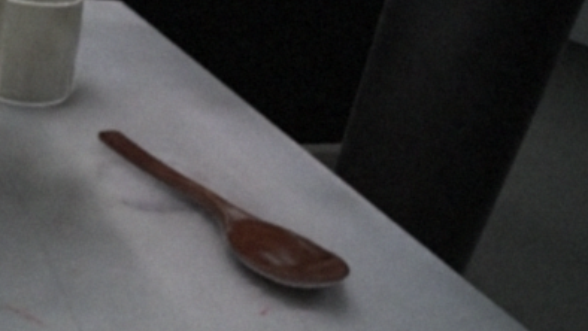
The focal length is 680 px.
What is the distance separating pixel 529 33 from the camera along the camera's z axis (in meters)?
0.47

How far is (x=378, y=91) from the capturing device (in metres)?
0.52

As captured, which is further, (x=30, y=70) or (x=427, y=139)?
(x=427, y=139)

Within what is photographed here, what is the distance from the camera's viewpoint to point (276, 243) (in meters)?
0.33

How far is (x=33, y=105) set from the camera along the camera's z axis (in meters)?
0.41

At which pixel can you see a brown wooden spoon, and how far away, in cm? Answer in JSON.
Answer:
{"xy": [287, 258], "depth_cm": 31.8}

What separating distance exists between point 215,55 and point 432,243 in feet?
4.80

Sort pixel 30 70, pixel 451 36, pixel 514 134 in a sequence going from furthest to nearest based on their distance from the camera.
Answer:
pixel 514 134 > pixel 451 36 > pixel 30 70

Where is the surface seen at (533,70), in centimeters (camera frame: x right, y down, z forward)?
(16.0, -6.4, 49.2)

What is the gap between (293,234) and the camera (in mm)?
330

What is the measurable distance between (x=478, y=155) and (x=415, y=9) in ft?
0.37

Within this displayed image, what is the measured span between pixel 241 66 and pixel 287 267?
1.71 m

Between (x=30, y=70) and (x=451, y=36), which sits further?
(x=451, y=36)

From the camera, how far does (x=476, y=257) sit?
6.342ft

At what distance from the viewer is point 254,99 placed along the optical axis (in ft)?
6.82

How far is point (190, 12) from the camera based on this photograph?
1793 mm

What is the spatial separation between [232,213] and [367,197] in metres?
0.23

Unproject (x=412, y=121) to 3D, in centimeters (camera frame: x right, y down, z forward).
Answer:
(8.3, -3.1, 50.5)
